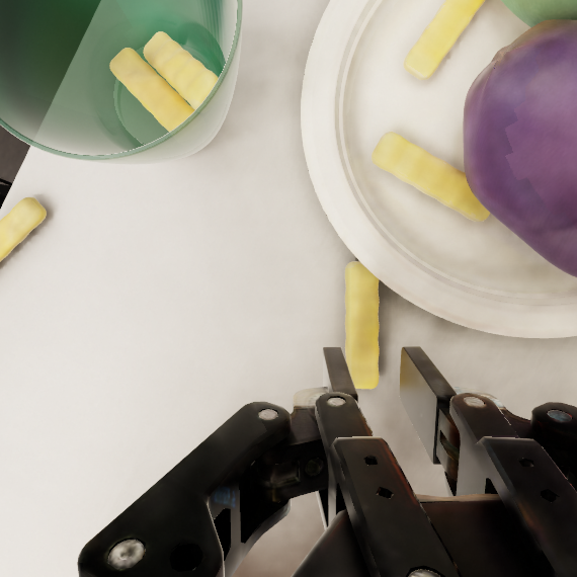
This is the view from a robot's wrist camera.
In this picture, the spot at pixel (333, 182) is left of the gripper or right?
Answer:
The spot at pixel (333, 182)? left.
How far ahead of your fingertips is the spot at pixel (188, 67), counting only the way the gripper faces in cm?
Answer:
Around 0.9 cm to go.
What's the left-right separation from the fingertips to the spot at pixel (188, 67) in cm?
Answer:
I'd say 6.6 cm left.
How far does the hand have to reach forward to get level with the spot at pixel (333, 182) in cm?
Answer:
Around 2.5 cm forward.
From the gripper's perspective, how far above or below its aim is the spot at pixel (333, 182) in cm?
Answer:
You need 6.9 cm up.
